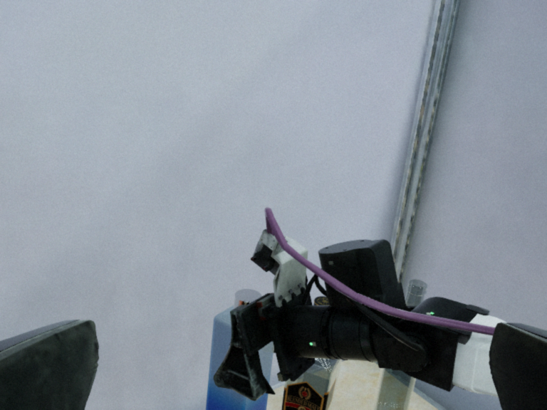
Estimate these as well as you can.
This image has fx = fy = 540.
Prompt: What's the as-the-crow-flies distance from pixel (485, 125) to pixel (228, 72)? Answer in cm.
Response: Roughly 45.8 centimetres.

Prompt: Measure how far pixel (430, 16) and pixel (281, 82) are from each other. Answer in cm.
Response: Roughly 33.3 centimetres.

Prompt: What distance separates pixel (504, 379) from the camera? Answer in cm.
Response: Roughly 11.3 centimetres.

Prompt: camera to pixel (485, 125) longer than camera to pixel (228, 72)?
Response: Yep.

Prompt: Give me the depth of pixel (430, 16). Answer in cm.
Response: Roughly 94.0 centimetres.

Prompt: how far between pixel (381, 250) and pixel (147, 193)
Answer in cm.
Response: Roughly 33.3 centimetres.

